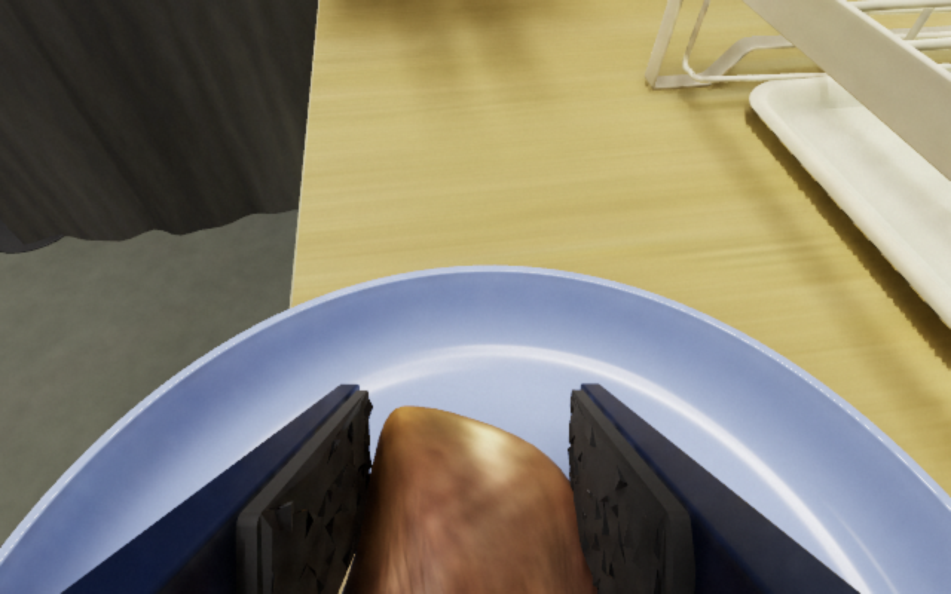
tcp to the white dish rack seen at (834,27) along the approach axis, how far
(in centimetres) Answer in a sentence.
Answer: Along the gripper's pointing direction, the white dish rack seen at (834,27) lies ahead of the fingertips by 6.5 centimetres.
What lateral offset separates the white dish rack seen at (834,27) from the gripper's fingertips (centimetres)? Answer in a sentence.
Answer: Lining my fingers up with the white dish rack seen at (834,27) takes a sideways move of 11.1 centimetres to the right.
